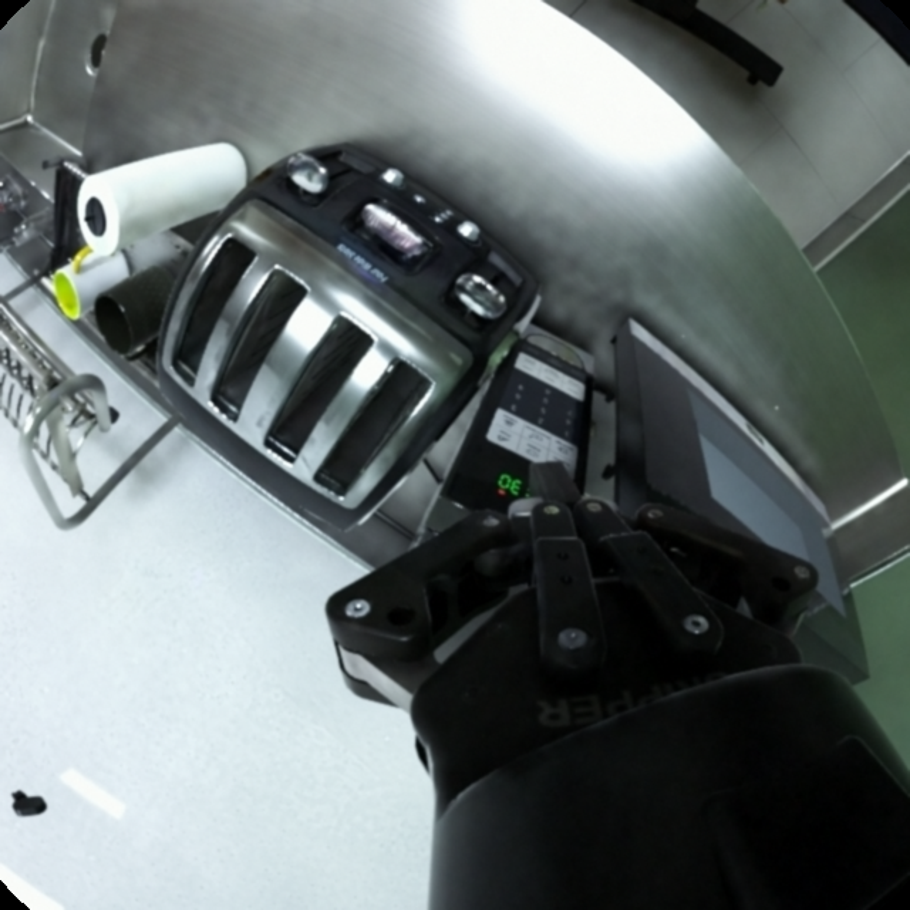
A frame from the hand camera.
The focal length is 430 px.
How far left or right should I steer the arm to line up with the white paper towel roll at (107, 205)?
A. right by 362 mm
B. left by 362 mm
B
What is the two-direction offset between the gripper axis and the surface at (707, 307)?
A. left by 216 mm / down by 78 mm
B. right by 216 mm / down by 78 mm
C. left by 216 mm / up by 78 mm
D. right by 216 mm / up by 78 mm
D
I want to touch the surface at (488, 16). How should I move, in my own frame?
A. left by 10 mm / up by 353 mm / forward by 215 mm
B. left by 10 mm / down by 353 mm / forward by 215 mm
A
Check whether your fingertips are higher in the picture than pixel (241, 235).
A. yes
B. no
B
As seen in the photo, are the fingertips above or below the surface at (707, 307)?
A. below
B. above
A
